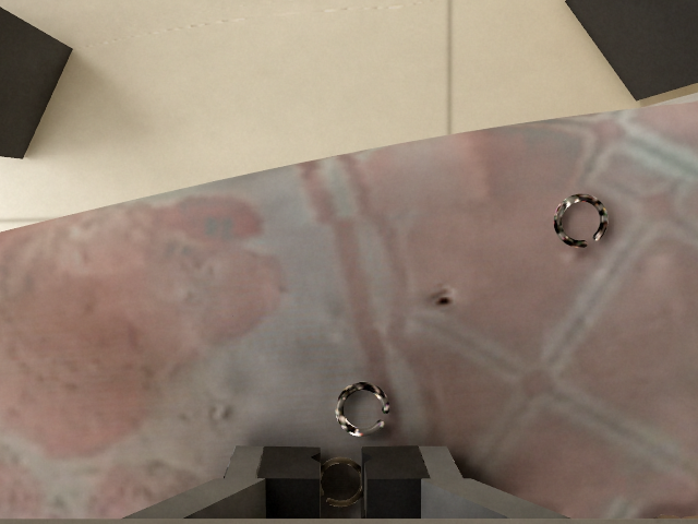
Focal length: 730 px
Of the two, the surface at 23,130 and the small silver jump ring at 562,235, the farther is the surface at 23,130.
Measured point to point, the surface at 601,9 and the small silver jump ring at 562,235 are 738 mm apart.
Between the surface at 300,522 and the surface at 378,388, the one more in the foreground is the surface at 300,522.
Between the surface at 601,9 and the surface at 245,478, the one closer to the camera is the surface at 245,478.
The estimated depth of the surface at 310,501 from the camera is 109 mm.
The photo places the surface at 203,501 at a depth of 98 mm.
